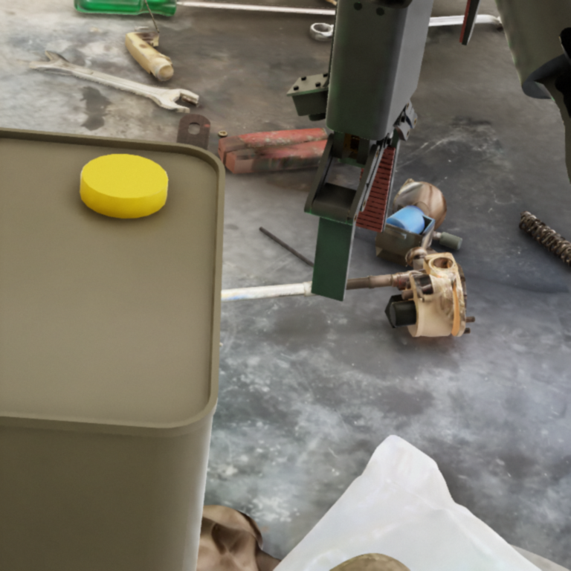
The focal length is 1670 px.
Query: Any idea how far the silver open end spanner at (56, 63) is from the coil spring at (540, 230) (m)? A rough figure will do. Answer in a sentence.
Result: The direct distance between the silver open end spanner at (56, 63) and the coil spring at (540, 230) works out to 0.5 m.
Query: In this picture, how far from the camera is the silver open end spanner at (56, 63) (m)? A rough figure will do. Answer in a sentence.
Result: The silver open end spanner at (56, 63) sits 1.6 m from the camera.
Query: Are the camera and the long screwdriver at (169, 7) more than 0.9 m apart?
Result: yes
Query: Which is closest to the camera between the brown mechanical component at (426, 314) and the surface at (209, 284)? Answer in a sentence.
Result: Of the brown mechanical component at (426, 314) and the surface at (209, 284), the lower depth value goes to the surface at (209, 284).
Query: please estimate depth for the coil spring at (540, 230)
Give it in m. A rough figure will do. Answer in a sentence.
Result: The depth of the coil spring at (540, 230) is 1.5 m.
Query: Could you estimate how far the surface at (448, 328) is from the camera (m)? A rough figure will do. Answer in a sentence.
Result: From the look of it, the surface at (448, 328) is 1.3 m from the camera.
